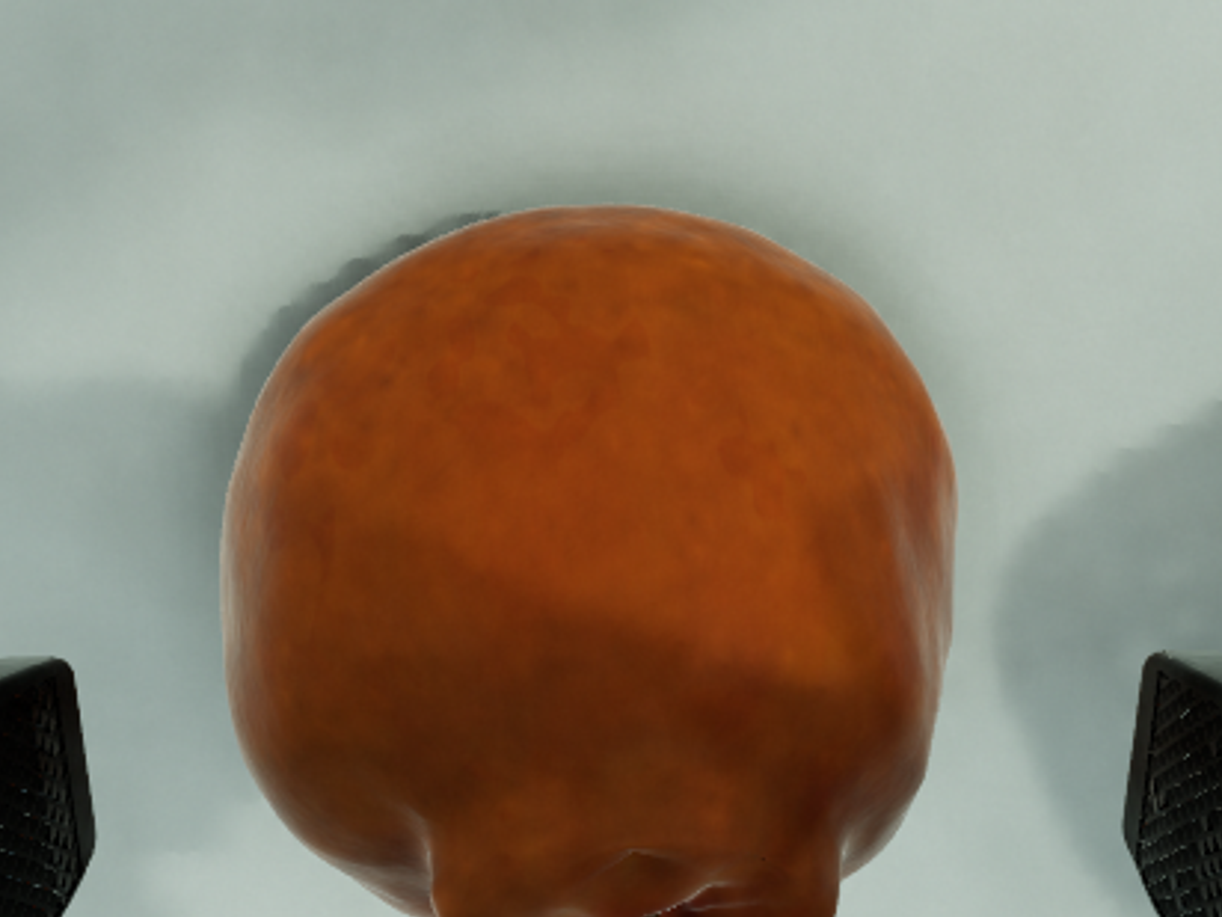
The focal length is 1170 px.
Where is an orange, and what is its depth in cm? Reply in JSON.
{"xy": [662, 568], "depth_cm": 10.2}
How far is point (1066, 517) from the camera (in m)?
0.17
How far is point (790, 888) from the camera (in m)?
0.10
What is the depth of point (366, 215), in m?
0.14
